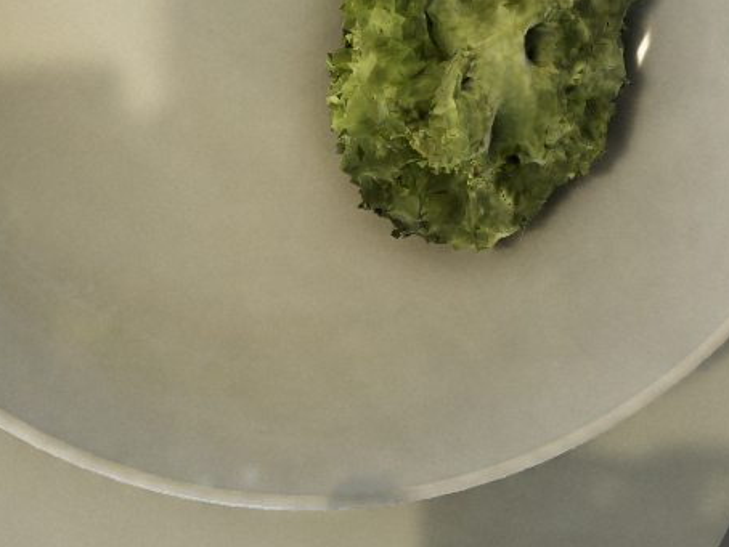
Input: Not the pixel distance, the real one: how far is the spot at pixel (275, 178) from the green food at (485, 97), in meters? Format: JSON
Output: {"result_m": 0.050}
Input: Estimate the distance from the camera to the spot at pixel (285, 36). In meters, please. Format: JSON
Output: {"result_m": 0.265}
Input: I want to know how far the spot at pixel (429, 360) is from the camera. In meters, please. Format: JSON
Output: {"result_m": 0.264}
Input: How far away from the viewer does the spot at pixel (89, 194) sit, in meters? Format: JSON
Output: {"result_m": 0.260}
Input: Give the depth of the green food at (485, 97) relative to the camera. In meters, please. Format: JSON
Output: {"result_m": 0.236}
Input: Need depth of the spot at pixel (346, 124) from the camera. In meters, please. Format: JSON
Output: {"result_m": 0.243}
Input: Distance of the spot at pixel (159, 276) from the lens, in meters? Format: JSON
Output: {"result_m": 0.263}
